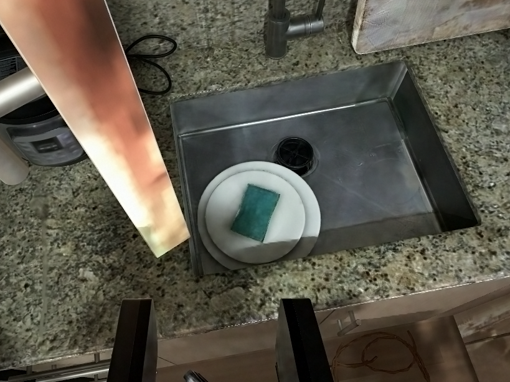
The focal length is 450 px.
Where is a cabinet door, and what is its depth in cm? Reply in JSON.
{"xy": [72, 70], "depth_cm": 9.3}
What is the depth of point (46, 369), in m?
0.992
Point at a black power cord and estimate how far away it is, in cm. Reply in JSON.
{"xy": [142, 56], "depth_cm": 100.7}
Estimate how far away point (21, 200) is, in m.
0.890
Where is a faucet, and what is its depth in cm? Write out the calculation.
Location: (278, 49)
Edges: (267, 33), (308, 35)
Size in pixels = sqrt((308 - 267)**2 + (35 - 33)**2) = 41 px
True size ~ 8.9 cm
Depth = focal length * true size / size in pixels = 450 * 8.9 / 41 = 97.7 cm
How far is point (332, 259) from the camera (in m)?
0.794
